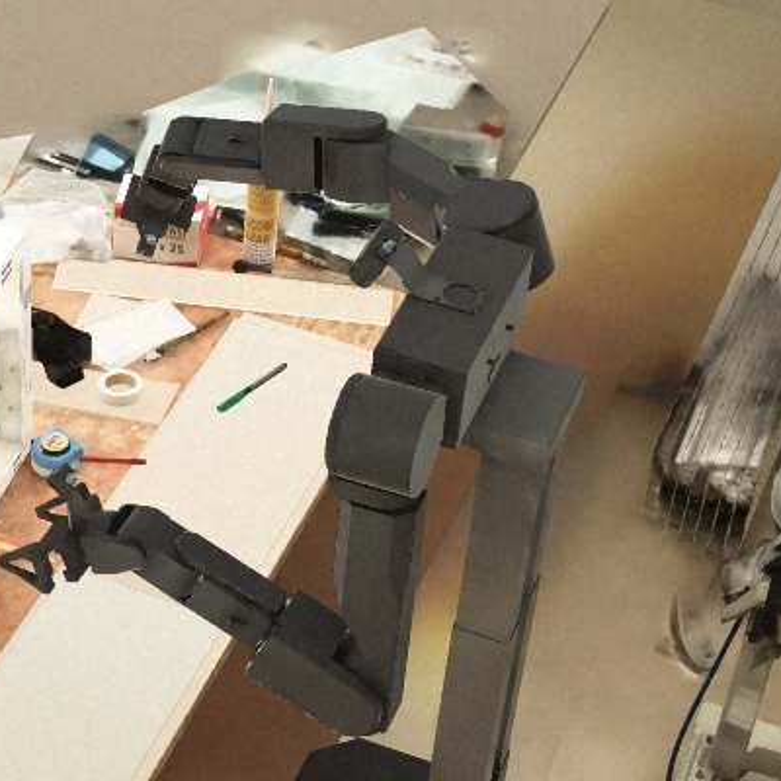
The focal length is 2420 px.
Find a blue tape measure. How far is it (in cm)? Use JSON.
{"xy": [45, 455], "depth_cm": 323.1}
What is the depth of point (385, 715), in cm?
288.5
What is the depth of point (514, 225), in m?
2.937
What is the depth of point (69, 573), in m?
2.930
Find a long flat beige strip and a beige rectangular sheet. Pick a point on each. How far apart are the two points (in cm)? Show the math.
Long flat beige strip: pixel (198, 291), depth ≈ 357.0 cm
Beige rectangular sheet: pixel (161, 395), depth ≈ 338.8 cm
Offset in the image plane ≈ 15.8 cm
Depth offset = 357.0 - 338.8 = 18.2 cm
Distance = √(offset in the image plane² + depth offset²) = √(15.8² + 18.2²) = 24.1 cm
